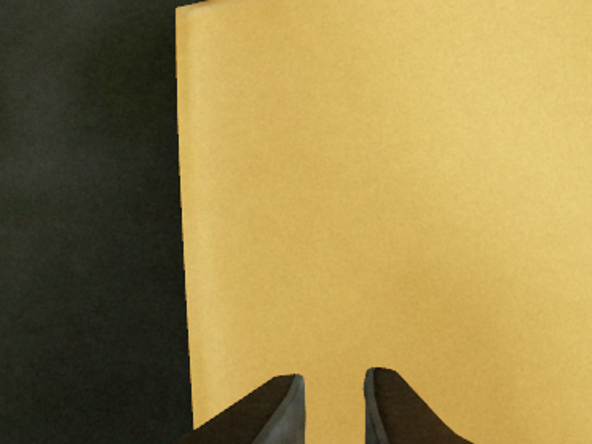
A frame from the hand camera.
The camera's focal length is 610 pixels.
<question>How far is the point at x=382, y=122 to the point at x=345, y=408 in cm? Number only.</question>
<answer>5.9</answer>
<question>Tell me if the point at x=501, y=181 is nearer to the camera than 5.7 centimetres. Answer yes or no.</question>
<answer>No</answer>
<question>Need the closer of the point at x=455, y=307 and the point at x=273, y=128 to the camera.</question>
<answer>point at x=455, y=307</answer>
